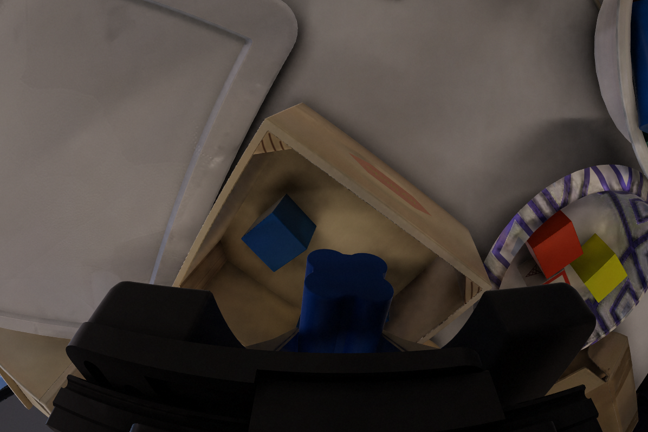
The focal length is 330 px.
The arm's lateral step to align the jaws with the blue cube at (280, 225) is 31 mm to the left.
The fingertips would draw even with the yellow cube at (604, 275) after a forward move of 16 mm.
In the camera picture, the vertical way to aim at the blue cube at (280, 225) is up.
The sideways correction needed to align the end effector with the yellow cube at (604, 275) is 177 mm to the right.
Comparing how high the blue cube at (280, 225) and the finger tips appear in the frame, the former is higher.
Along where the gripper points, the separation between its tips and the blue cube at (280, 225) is 49 mm.
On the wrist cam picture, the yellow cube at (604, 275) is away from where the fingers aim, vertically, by 12 mm up.
